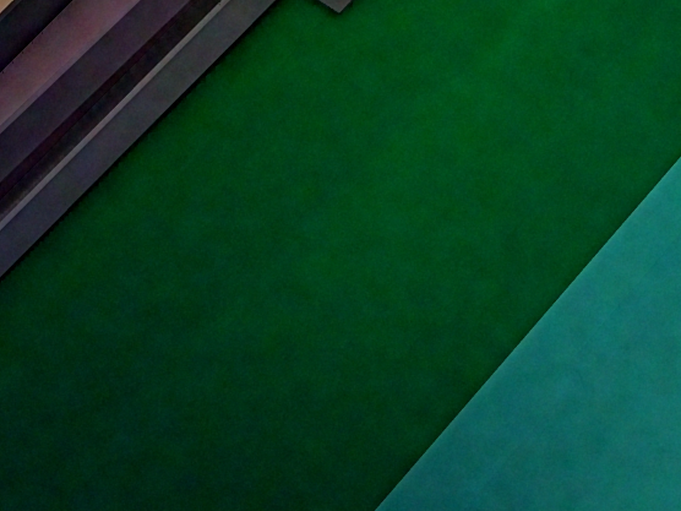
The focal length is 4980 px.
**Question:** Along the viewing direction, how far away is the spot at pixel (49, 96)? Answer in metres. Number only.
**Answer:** 1.56

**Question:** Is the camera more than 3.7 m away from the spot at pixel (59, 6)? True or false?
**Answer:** False

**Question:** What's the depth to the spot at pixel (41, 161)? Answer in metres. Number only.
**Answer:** 1.59

